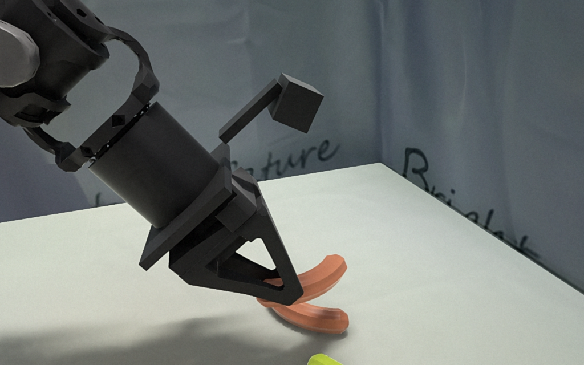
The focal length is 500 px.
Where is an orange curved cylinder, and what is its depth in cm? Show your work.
Location: (327, 273)
Opposite edges: (309, 269), (324, 293)
Span in pixels = √((324 − 309)² + (293 − 269)²) = 28 px
Actual span ≈ 1.9 cm
Depth = focal length × actual span / span in pixels = 500 × 1.9 / 28 = 33.9 cm
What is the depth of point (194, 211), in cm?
27.4
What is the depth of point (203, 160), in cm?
30.1
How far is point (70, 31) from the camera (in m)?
0.262
